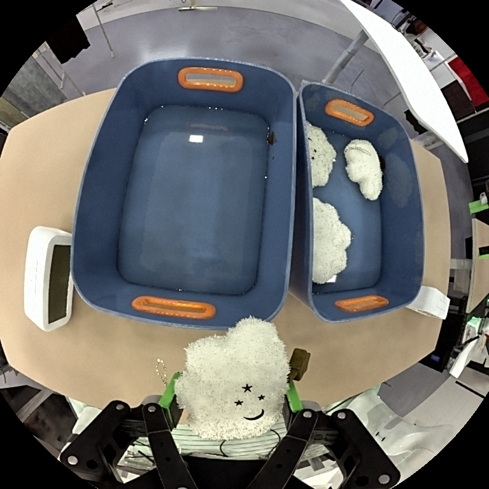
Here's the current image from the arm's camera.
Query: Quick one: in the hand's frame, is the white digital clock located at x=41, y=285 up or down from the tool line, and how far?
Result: Up: 0.06 metres.
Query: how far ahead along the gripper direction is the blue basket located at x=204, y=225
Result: 0.10 metres.
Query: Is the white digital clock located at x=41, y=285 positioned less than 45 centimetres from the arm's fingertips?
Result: yes
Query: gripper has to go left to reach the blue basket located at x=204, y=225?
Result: yes
